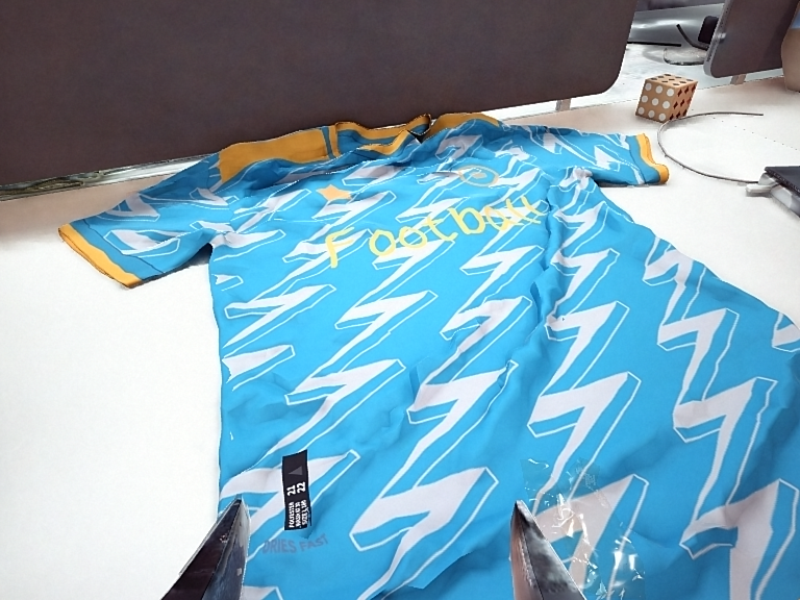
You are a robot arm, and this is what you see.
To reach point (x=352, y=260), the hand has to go left.
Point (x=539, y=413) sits 9.9 inches from the gripper's fingertips.
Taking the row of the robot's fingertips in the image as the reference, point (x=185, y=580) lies below it.
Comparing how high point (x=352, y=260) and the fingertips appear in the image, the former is higher.
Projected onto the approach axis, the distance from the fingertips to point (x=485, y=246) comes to 15.1 inches.
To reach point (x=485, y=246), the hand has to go right.
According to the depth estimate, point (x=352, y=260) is 19.4 inches from the camera.
